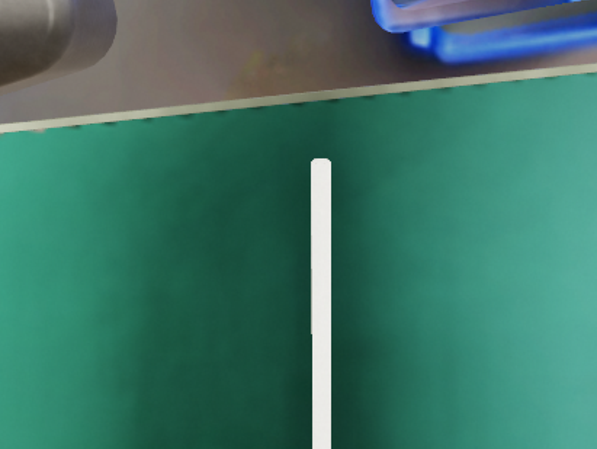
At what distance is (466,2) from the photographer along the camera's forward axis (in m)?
0.676

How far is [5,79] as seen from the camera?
2.046 feet

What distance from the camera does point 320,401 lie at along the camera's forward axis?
0.580ft

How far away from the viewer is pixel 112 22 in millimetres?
767

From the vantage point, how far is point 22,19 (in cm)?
60.4

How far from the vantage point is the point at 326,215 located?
0.165 meters

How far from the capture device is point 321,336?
0.173 m

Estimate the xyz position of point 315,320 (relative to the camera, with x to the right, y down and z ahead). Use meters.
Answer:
(0.004, 0.023, 0.172)

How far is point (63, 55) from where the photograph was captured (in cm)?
63.2

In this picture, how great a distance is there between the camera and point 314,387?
177 mm
